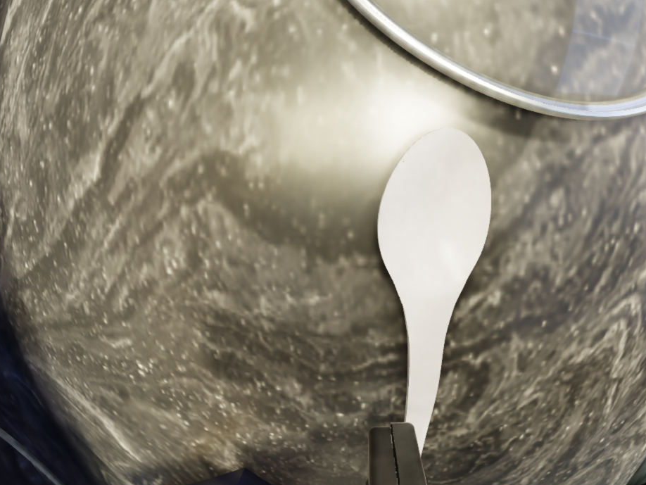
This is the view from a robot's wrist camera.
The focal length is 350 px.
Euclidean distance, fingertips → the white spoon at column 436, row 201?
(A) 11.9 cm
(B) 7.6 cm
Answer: (B) 7.6 cm
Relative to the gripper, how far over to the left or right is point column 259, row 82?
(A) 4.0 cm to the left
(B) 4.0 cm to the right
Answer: (A) 4.0 cm to the left
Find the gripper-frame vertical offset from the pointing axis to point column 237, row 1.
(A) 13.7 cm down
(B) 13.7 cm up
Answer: (B) 13.7 cm up
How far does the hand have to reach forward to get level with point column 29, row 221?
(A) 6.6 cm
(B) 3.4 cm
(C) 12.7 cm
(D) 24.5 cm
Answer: (B) 3.4 cm
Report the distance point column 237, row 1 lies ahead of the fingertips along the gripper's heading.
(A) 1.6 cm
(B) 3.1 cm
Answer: (A) 1.6 cm
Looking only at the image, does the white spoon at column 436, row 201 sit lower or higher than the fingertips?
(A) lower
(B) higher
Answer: (B) higher
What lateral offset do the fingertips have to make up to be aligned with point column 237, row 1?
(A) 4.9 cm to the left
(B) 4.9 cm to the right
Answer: (A) 4.9 cm to the left
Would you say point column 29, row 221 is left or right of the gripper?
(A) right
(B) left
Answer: (B) left
